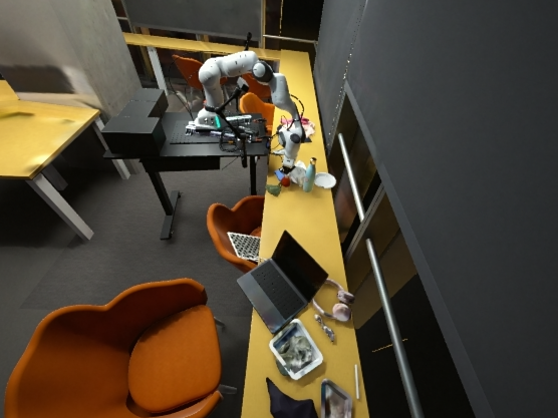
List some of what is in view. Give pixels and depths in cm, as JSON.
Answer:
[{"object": "laptop", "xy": [268, 284], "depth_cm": 114.4}, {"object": "chair", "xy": [91, 362], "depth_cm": 106.9}, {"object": "pink headphones", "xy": [343, 309], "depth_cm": 103.1}, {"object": "white rectangular container", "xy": [299, 350], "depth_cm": 94.5}]

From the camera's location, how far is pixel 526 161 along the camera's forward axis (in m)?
0.38

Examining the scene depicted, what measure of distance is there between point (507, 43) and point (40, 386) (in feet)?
5.41

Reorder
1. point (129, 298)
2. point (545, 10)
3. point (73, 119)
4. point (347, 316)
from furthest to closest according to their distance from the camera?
point (73, 119) → point (129, 298) → point (347, 316) → point (545, 10)

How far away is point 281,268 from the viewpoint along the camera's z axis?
1.19m

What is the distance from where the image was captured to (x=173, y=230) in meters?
2.25

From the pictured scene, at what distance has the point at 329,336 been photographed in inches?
39.28

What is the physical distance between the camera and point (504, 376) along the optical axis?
0.40 metres

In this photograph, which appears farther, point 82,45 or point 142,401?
point 82,45

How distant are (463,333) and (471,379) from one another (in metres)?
0.08

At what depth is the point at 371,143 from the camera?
105.2 cm

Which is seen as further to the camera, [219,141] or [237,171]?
[237,171]

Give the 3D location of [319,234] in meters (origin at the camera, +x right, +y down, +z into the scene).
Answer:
(0.246, 0.147, 1.379)

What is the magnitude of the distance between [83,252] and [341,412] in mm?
2229

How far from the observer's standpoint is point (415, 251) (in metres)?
0.68

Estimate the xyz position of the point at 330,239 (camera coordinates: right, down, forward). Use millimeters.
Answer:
(308, 174, 1359)

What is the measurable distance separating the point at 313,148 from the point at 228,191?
1.12 m

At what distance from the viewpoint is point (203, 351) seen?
1.22 metres
